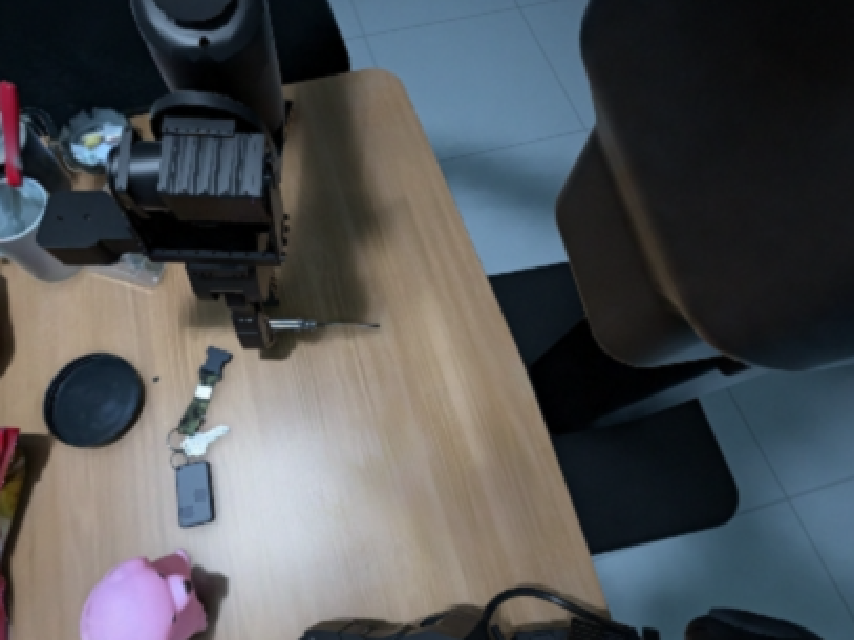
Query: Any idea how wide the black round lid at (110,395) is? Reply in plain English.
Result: I'd say 107 mm.
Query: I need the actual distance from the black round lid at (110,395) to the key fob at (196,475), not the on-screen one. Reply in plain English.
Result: approx 134 mm
